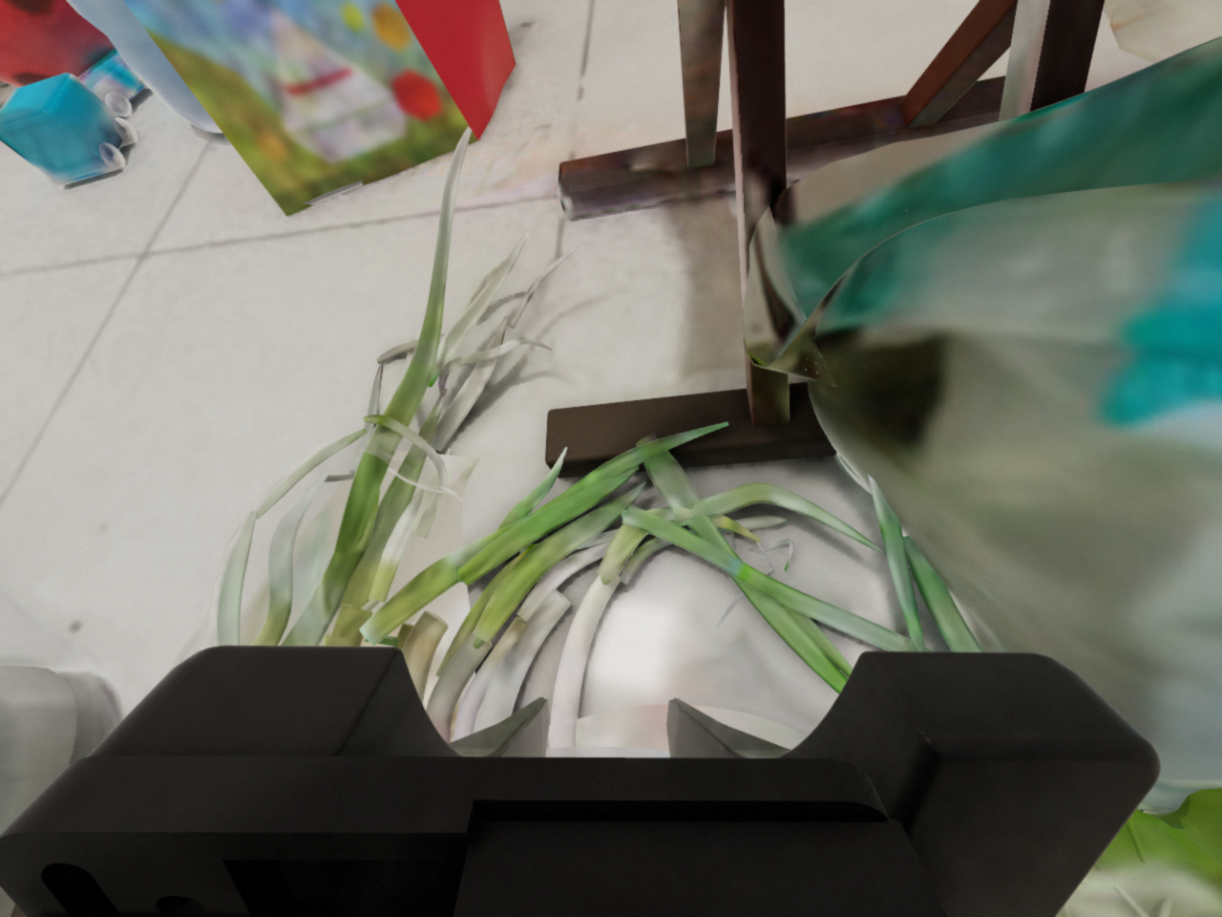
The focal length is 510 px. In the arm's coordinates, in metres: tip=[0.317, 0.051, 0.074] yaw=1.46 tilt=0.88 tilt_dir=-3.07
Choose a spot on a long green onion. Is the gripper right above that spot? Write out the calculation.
Long green onion: at (588, 620)
Going straight down, the gripper lands at: (648, 703)
Error right in the picture ~ -0.026 m
Error up in the picture ~ 0.036 m
Picture right, in the arm's axes = (cos(yaw), sin(yaw)) = (cos(1.46), sin(1.46)) = (0.111, 0.994)
Picture up, in the arm's axes = (-sin(yaw), cos(yaw)) = (-0.994, 0.111)
Move = error right * picture right + error up * picture up = -0.026 * (0.111, 0.994) + 0.036 * (-0.994, 0.111) = (-0.039, -0.022) m
Goal = tip + move = (0.317, 0.051) + (-0.039, -0.022) = (0.278, 0.029) m
Length of the move = sqrt((-0.039)**2 + (-0.022)**2) = 0.045 m
Lined up (within 0.02 m)? 0.045 >= 0.02, so no
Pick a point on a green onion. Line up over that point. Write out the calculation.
Green onion: at (856, 629)
Going straight down, the gripper lands at: (648, 703)
Error right in the picture ~ 0.091 m
Error up in the picture ~ 0.029 m
Picture right, in the arm's axes = (cos(yaw), sin(yaw)) = (cos(1.46), sin(1.46)) = (0.111, 0.994)
Picture up, in the arm's axes = (-sin(yaw), cos(yaw)) = (-0.994, 0.111)
Move = error right * picture right + error up * picture up = 0.091 * (0.111, 0.994) + 0.029 * (-0.994, 0.111) = (-0.019, 0.094) m
Goal = tip + move = (0.317, 0.051) + (-0.019, 0.094) = (0.298, 0.145) m
Length of the move = sqrt((-0.019)**2 + 0.094**2) = 0.096 m
Lined up before moving (within 0.02 m)? 0.096 >= 0.02, so no
